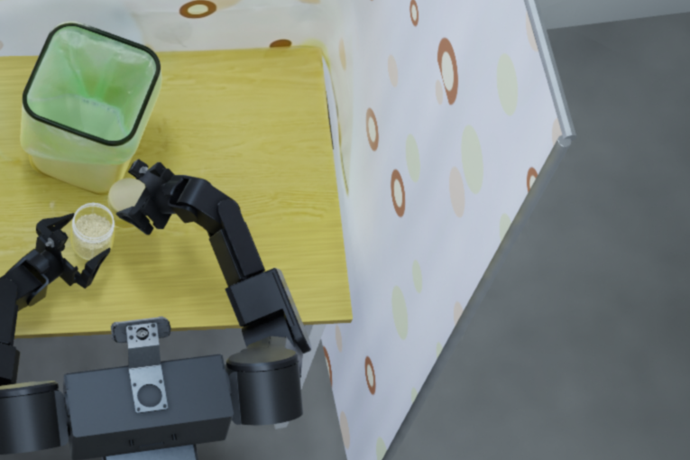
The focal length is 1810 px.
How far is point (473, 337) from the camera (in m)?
4.485
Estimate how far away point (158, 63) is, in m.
3.496
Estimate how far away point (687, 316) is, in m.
4.599
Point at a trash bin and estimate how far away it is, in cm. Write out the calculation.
Position in the image: (98, 108)
Endpoints: (27, 83), (144, 130)
Span in the image = √((144 - 27)² + (130 - 83)²) = 126 px
Real span ≈ 23.7 cm
Distance from the camera = focal length × real span / span in the image = 1810 × 23.7 / 126 = 340.5 cm
